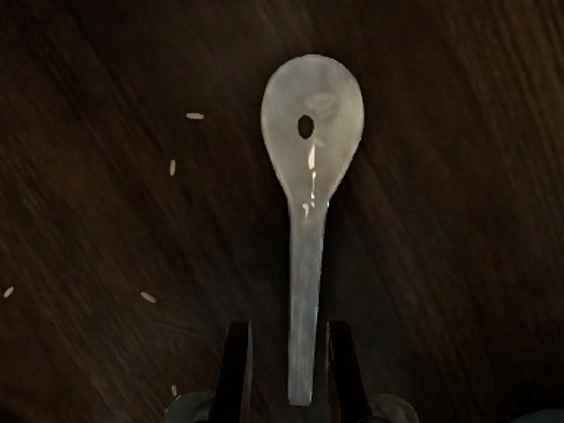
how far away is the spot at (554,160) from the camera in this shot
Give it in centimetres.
16.5 cm
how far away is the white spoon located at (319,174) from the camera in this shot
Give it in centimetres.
16.5 cm
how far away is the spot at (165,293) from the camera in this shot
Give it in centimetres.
18.3 cm
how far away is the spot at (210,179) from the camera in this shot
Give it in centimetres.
16.9 cm
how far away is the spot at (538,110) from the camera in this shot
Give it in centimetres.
16.0 cm
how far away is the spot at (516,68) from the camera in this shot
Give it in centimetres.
15.6 cm
